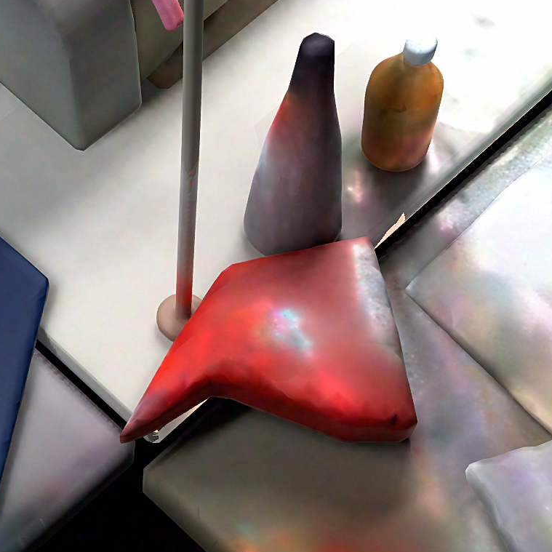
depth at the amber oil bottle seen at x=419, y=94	2.05 m.
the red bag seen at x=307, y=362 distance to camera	2.01 m.
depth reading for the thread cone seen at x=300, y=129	1.97 m.
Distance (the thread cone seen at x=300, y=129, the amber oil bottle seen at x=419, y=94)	0.15 m.
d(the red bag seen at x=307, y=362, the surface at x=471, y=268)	0.24 m.
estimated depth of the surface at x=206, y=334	2.01 m.
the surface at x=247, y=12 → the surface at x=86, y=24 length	0.29 m.
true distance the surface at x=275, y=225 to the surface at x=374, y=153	0.16 m.
